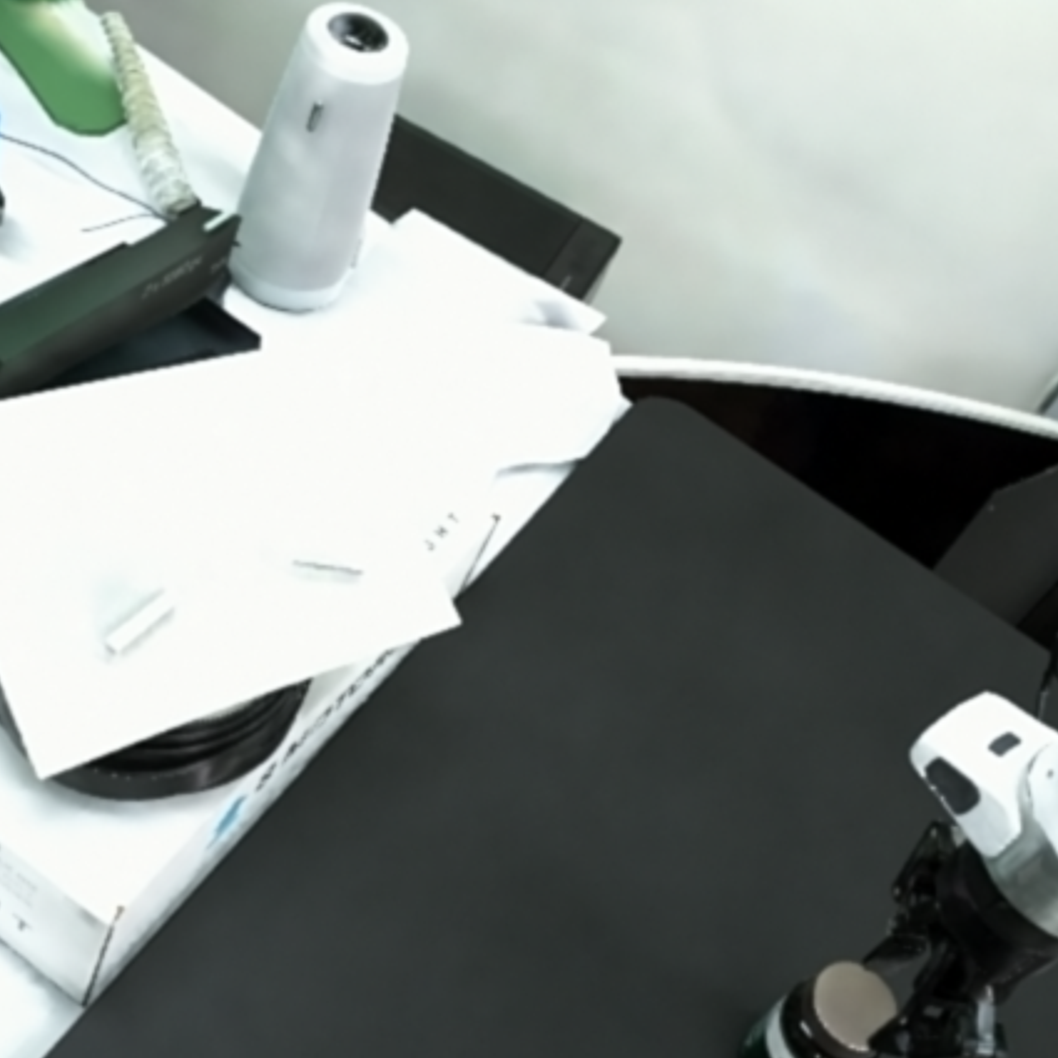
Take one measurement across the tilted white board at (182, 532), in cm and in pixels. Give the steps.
Real size ≈ 21.3 cm
Endpoints: (125, 376), (245, 701)
Apparent size = √((245 − 125)² + (701 − 376)²) = 346 px
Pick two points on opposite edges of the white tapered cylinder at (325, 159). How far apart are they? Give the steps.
Real size ≈ 10.1 cm
Endpoints: (259, 138), (377, 177)
Apparent size = √((377 − 259)² + (177 − 138)²) = 124 px
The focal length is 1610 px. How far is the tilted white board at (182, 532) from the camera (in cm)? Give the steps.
Distance = focal length × real size / apparent size = 1610 × 21.3 / 346 = 99.1 cm
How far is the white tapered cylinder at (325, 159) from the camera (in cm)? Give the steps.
Distance = focal length × real size / apparent size = 1610 × 10.1 / 124 = 131.1 cm
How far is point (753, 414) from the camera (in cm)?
190.1
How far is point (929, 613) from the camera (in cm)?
137.4
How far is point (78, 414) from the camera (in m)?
0.960
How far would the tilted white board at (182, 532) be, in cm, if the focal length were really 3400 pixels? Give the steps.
Distance = focal length × real size / apparent size = 3400 × 21.3 / 346 = 209.3 cm
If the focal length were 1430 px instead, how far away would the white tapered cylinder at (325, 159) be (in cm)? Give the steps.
Distance = focal length × real size / apparent size = 1430 × 10.1 / 124 = 116.5 cm
